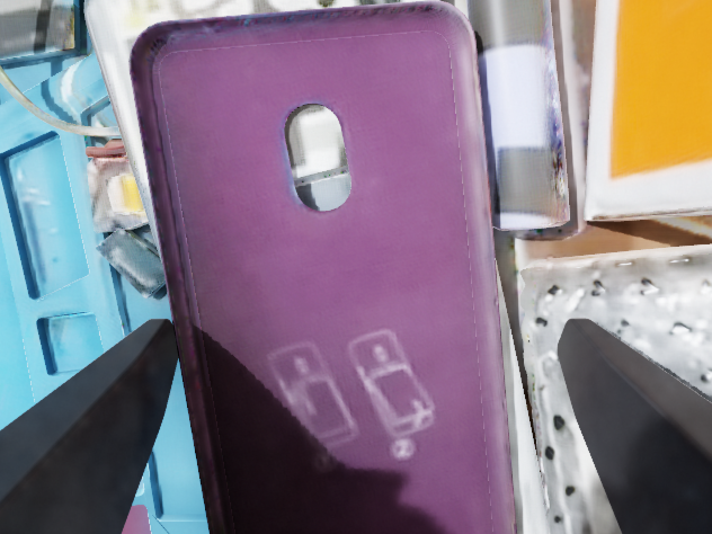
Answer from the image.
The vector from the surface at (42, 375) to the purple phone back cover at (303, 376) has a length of 6.9 centimetres.
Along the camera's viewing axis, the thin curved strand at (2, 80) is 9.7 centimetres out.
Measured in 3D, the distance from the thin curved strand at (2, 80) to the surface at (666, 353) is 15.4 centimetres.
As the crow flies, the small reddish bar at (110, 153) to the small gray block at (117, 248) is 2.3 centimetres.
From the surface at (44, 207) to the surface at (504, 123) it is 11.4 centimetres.
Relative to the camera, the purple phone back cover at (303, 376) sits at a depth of 10.1 centimetres.
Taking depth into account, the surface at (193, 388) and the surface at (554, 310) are 8.6 centimetres apart.
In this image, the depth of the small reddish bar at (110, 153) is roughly 10.2 centimetres.
